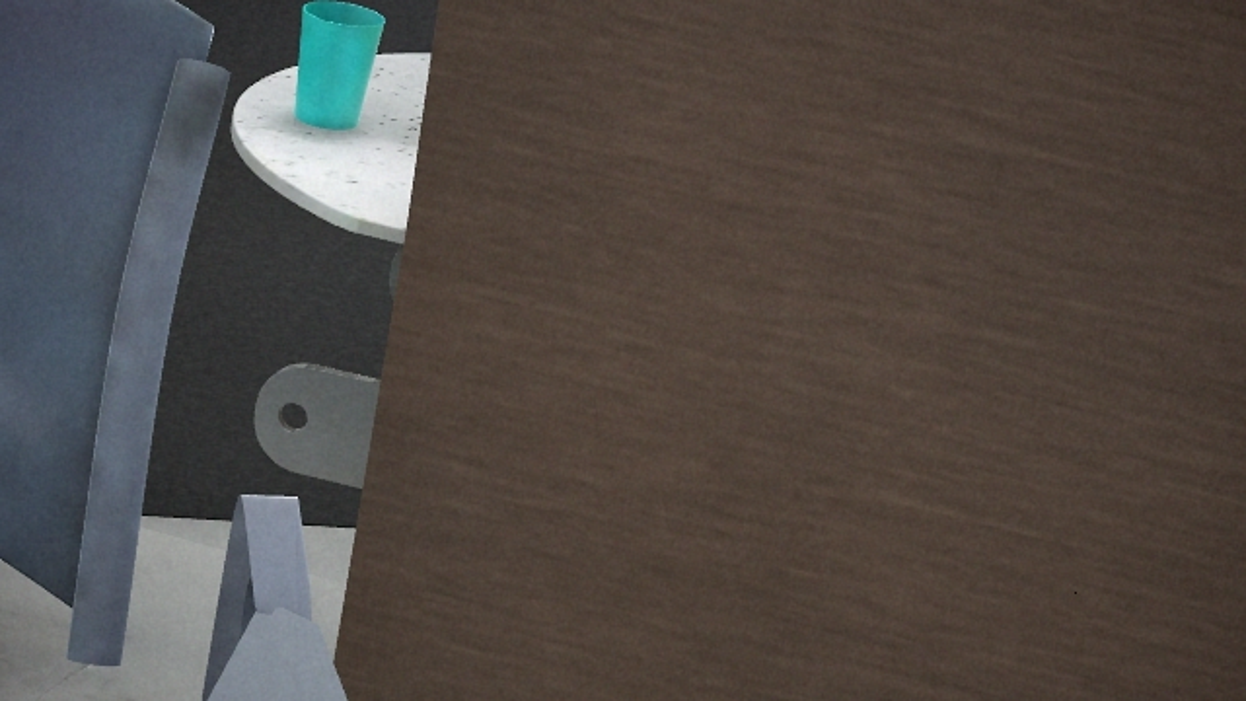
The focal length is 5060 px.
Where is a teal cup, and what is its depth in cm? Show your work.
Location: (324, 94)
Edges: (300, 57), (369, 74)
Size in pixels = √((369 - 300)² + (74 - 57)²) = 71 px
Physical size ≈ 4.2 cm
Distance = focal length · physical size / size in pixels = 5060 · 4.2 / 71 = 299.3 cm
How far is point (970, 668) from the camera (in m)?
2.812
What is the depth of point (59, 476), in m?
2.189
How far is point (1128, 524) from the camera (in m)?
2.768
